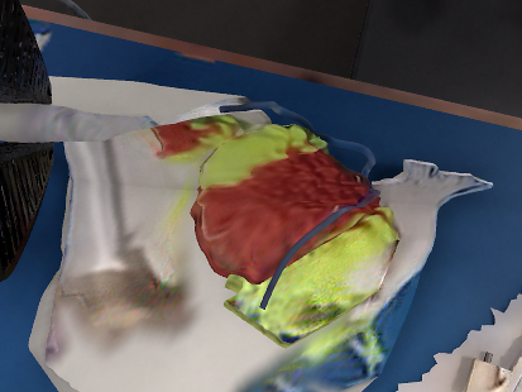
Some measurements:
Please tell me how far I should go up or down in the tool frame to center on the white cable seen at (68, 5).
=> Approximately 5.1 cm up.
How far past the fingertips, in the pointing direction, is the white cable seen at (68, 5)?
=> The white cable seen at (68, 5) is 12.2 cm ahead.
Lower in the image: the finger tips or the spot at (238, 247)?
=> The spot at (238, 247) is lower in the image.
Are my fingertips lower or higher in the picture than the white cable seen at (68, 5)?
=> The fingertips are lower in the picture.
